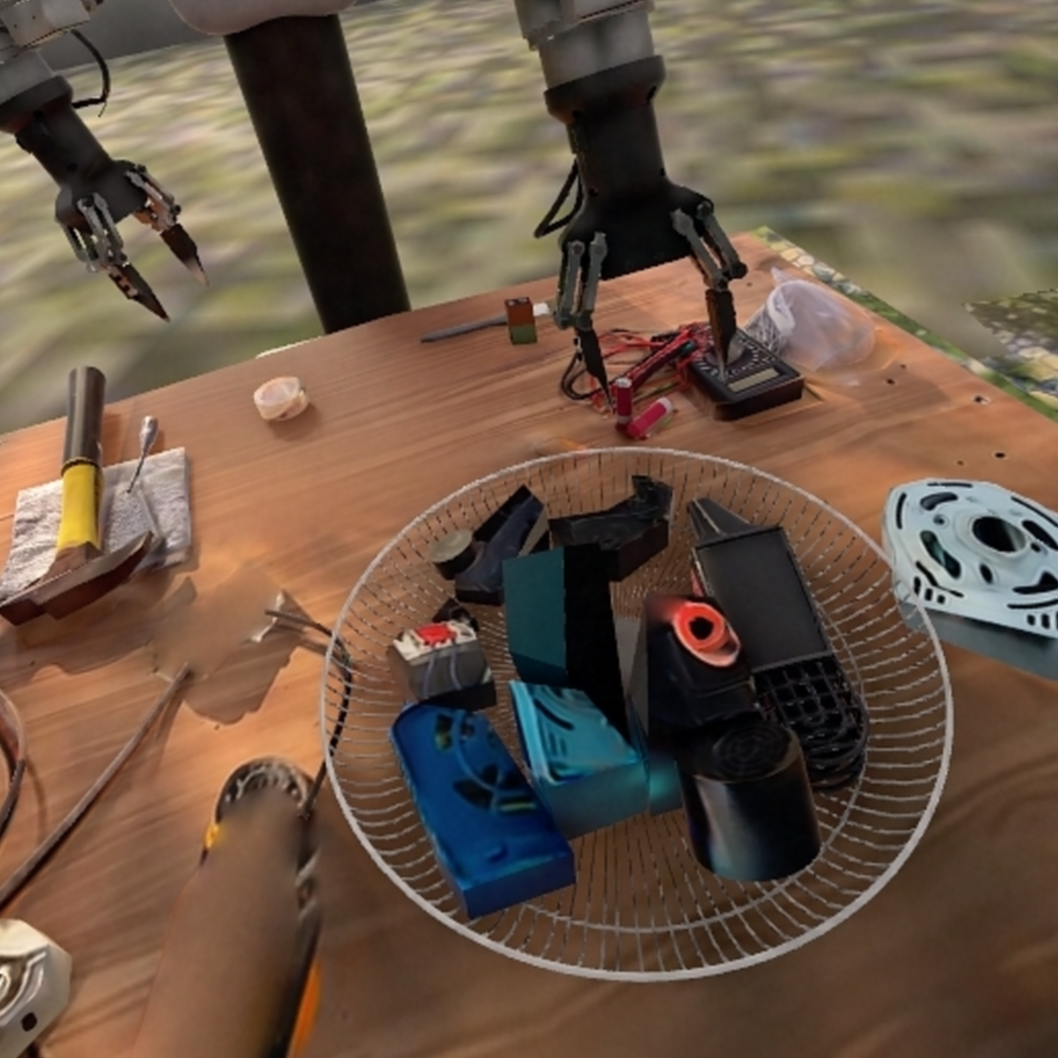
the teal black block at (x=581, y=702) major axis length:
158mm
